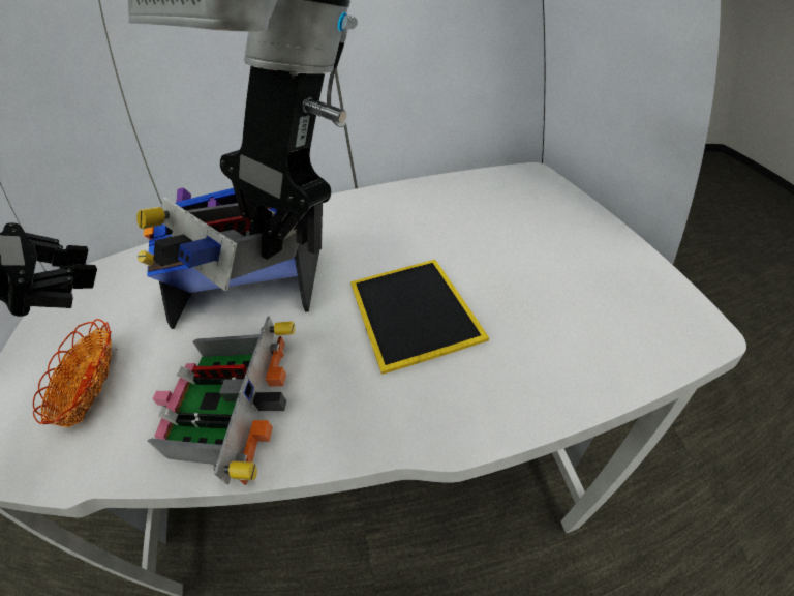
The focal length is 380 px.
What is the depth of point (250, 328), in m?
0.441
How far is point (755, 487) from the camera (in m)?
0.706
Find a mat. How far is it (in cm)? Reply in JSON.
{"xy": [418, 319], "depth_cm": 41.3}
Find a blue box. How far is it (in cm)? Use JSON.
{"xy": [175, 290], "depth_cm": 46.8}
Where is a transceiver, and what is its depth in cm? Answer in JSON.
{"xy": [188, 256], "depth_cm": 22.5}
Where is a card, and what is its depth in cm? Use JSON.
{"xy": [219, 414], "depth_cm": 32.3}
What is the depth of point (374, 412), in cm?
33.4
